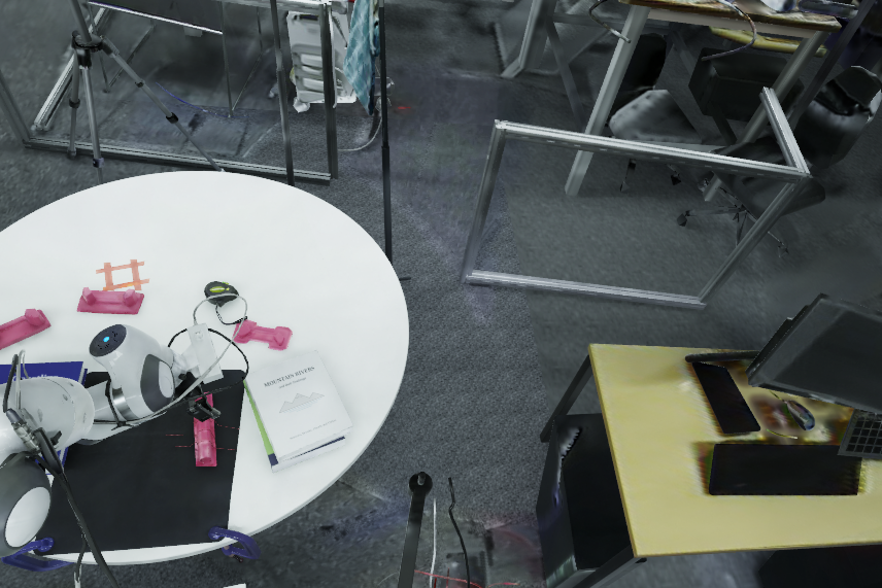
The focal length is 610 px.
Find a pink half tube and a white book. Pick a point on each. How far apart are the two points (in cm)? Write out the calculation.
Pink half tube: pixel (206, 454), depth: about 142.0 cm
White book: pixel (300, 422), depth: about 145.9 cm
Gap across the image: about 21.5 cm
Depth gap = 145.9 - 142.0 = 3.9 cm
Distance = sqrt(gap across the image^2 + depth gap^2) = sqrt(21.5^2 + 3.9^2) = 21.9 cm
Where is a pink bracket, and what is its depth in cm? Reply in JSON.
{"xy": [35, 323], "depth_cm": 153.3}
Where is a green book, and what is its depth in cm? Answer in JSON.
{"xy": [318, 451], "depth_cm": 148.4}
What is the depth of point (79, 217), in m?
1.772
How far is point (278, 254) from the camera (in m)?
1.837
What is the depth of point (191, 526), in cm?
134.9
